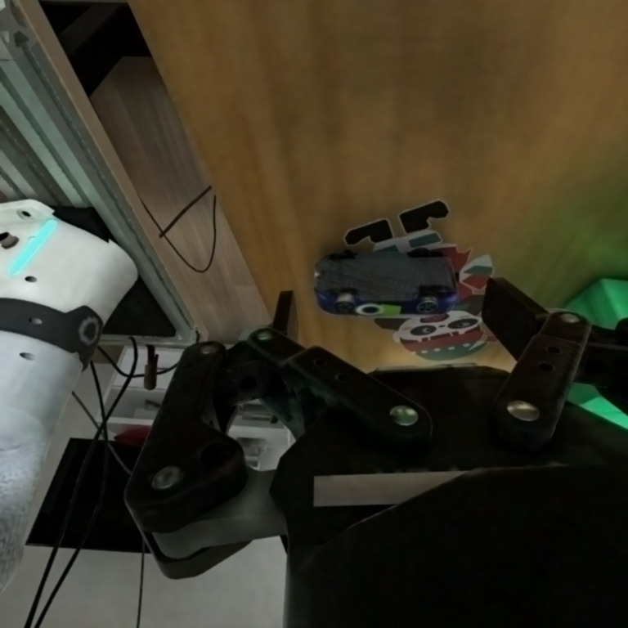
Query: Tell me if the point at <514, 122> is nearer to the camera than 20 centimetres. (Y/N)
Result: Y
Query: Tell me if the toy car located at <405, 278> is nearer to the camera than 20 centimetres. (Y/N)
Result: Y
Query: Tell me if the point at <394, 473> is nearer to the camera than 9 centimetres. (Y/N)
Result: Y
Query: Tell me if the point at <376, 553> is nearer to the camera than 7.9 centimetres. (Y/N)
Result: Y
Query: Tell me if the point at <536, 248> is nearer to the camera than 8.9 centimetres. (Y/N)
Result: N
